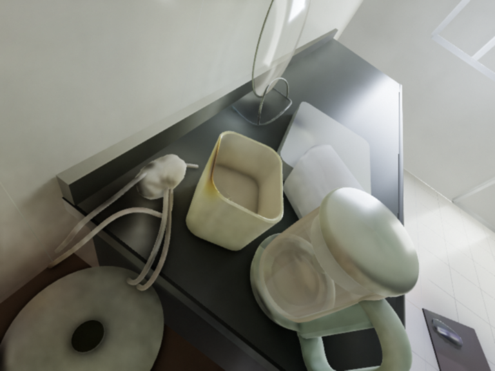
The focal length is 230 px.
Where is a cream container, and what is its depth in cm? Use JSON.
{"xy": [250, 167], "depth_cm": 42.0}
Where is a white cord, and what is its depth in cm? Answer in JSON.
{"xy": [172, 172], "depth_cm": 39.5}
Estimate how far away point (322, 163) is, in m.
0.521
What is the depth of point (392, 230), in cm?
27.3
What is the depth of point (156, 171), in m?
0.381
